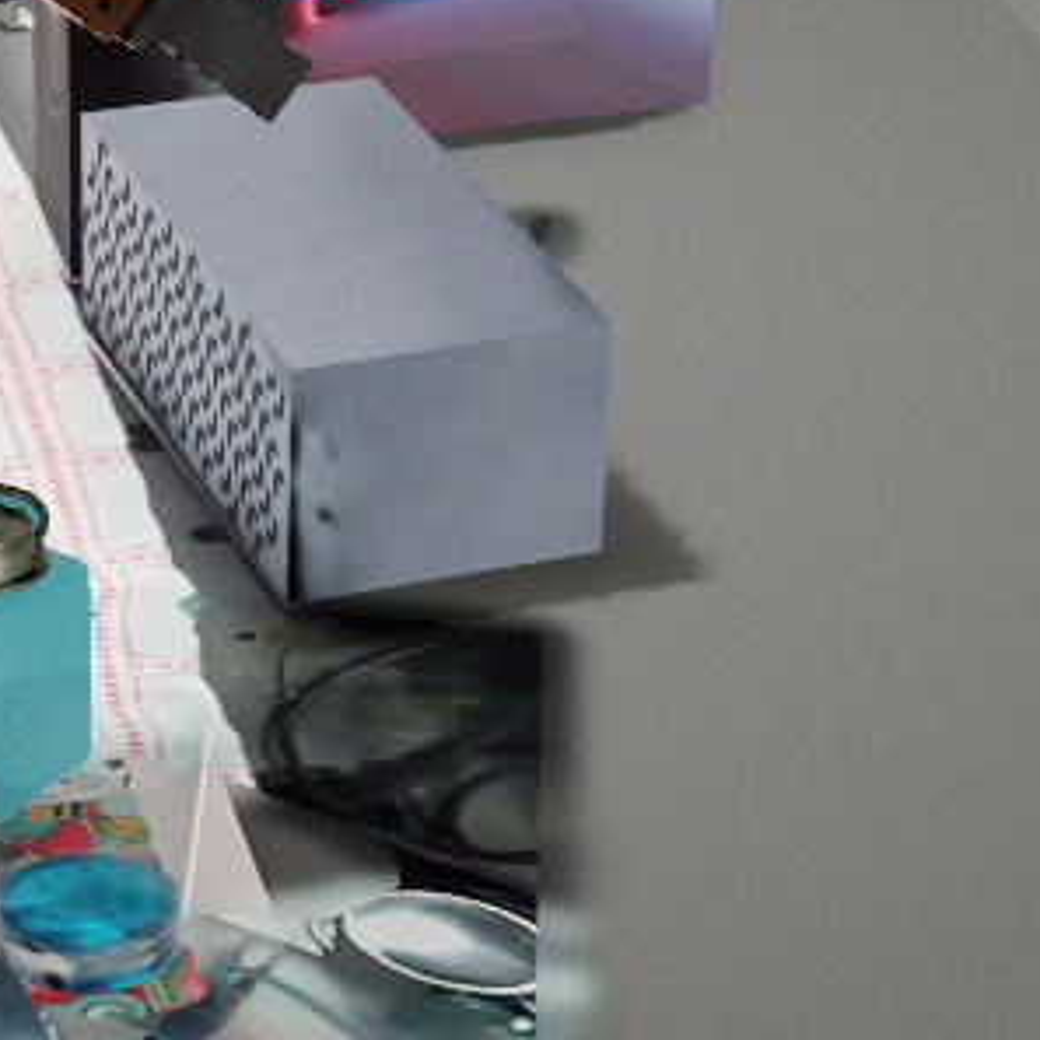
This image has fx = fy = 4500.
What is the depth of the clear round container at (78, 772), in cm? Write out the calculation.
Physical size ~ 10.1 cm
Edge pixels: (84, 668), (84, 994)
Size in pixels = 994 - 668 = 326 px
Depth = focal length * physical size / size in pixels = 4500 * 10.1 / 326 = 139.4 cm
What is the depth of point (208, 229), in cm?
164.4
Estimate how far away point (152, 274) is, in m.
1.68
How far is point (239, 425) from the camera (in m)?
1.61
